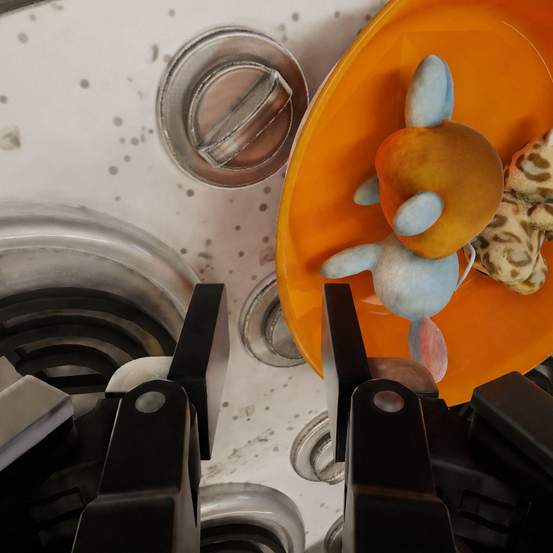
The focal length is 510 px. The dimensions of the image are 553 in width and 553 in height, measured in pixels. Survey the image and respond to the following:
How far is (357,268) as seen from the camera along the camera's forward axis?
18.2 cm

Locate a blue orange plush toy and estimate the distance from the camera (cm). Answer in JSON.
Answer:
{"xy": [453, 202], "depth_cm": 15.2}

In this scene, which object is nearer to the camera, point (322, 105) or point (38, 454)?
point (38, 454)

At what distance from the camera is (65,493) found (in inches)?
3.20

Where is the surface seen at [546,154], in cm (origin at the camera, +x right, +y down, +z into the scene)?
(9.7, -4.4, 18.2)

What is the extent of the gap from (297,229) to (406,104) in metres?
0.06

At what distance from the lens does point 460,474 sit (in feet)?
0.26

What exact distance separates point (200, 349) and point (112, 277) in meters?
0.10

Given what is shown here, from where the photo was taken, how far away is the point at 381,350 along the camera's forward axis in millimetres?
206

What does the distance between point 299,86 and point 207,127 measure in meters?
0.04

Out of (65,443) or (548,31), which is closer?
(65,443)

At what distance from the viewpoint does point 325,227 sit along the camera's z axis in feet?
0.63

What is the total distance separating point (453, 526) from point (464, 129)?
0.383 feet

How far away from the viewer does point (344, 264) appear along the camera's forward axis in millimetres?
181

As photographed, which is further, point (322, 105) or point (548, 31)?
point (548, 31)

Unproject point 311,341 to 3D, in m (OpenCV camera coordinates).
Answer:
(0.012, 0.021, 0.167)

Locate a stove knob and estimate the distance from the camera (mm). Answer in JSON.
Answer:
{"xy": [239, 113], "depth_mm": 163}

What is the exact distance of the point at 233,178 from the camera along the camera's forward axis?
7.23 inches

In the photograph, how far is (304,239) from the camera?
0.622 feet
